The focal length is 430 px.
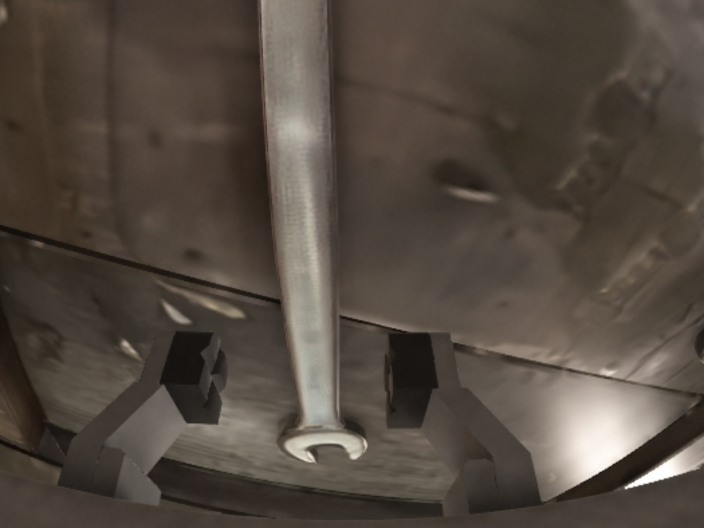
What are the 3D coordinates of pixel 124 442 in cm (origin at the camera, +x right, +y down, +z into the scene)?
(-4.8, 3.7, 7.6)

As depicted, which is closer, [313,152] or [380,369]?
[313,152]

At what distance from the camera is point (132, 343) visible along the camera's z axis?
145mm

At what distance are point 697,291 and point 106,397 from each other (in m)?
0.257

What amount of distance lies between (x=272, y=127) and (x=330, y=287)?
0.048 metres

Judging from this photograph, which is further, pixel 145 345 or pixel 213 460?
pixel 213 460

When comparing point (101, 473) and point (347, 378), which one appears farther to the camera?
point (347, 378)

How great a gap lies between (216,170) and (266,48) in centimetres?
3.5

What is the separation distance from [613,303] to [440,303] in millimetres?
65

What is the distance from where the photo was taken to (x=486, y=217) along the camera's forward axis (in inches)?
4.34

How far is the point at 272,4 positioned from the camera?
7.0cm

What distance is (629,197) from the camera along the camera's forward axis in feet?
0.342

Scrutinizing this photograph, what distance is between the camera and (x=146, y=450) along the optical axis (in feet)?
0.274

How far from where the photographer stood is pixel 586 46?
7.9 cm

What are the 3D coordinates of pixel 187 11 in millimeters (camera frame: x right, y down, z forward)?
(-34, -53, 75)

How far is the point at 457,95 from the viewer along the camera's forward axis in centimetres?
8.9

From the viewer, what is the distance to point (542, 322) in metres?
0.138
